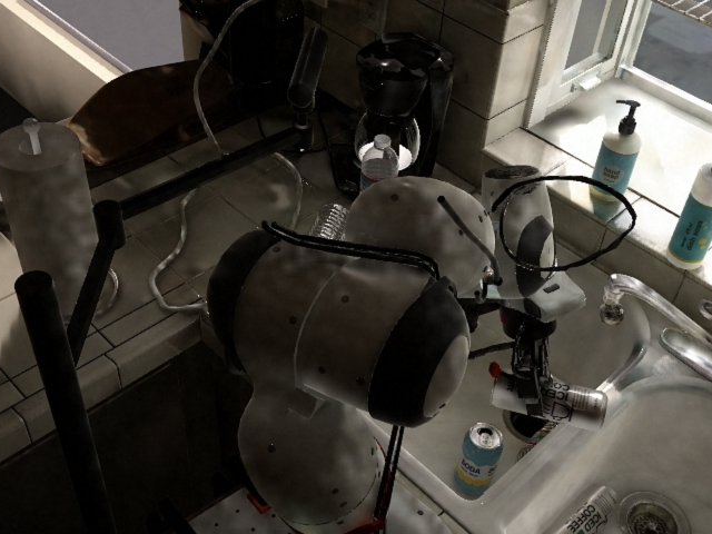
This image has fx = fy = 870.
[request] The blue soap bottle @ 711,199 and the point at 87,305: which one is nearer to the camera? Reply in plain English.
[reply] The closer one is the point at 87,305.
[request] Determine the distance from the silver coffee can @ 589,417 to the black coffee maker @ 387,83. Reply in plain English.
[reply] Roughly 65.3 centimetres in a straight line.
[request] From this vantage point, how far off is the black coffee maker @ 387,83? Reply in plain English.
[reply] Somewhere near 147.9 centimetres.
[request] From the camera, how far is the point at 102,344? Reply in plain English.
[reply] The depth is 133.8 centimetres.
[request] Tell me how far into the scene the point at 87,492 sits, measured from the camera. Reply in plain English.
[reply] Maybe 105.4 centimetres.
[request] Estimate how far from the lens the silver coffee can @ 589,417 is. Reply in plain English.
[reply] Roughly 118.3 centimetres from the viewpoint.
